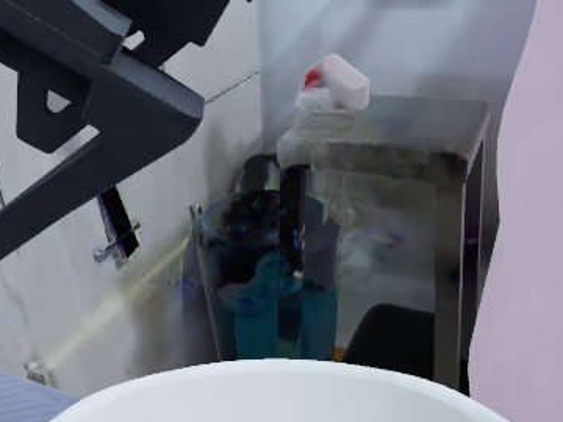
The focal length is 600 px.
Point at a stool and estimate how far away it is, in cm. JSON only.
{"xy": [383, 127], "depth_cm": 80.2}
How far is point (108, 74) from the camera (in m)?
0.117
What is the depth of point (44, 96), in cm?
22.6
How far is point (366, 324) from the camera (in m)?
1.158
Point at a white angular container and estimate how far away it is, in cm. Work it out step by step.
Location: (352, 86)
Edge pixels: (303, 82), (369, 82)
Apparent size = 369 − 303 = 66 px
True size ≈ 8.4 cm
Depth = focal length × true size / apparent size = 600 × 8.4 / 66 = 76.4 cm
